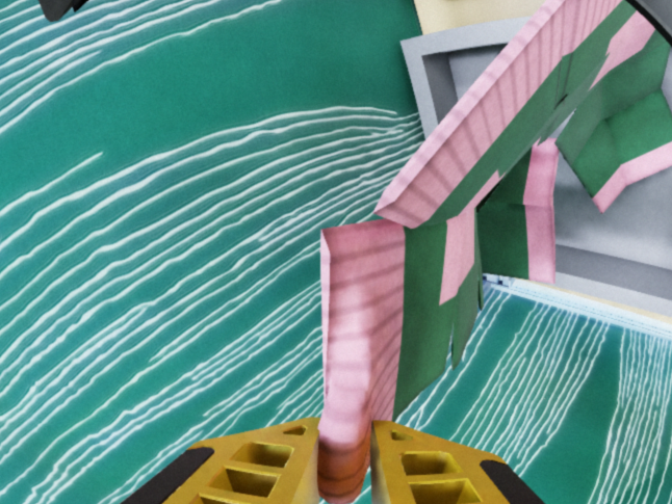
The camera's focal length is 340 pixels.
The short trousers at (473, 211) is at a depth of 197 mm.
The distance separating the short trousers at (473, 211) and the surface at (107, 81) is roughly 250 mm.
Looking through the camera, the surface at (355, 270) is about 88 mm away.
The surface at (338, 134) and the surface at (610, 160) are 269 mm apart.
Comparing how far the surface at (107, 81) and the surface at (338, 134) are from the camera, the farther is the surface at (338, 134).
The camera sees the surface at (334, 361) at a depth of 83 mm.
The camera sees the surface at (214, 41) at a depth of 203 mm.
